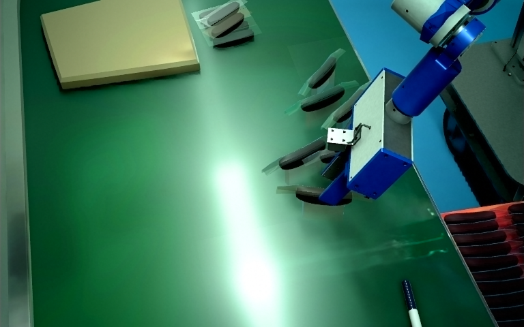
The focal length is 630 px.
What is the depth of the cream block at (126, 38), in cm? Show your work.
Real size: about 28.0 cm
Endpoints: (49, 49), (190, 30)
Apparent size = sqrt((190 - 49)^2 + (49 - 30)^2) = 142 px
Distance = focal length * real size / apparent size = 630 * 28.0 / 142 = 124.2 cm
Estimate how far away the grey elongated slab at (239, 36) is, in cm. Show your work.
Real size: about 11.2 cm
Endpoints: (208, 44), (261, 31)
Apparent size = sqrt((261 - 208)^2 + (44 - 31)^2) = 55 px
Distance = focal length * real size / apparent size = 630 * 11.2 / 55 = 128.3 cm
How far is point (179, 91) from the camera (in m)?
1.19
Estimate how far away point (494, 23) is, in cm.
250.1
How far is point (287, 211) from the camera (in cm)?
99.2
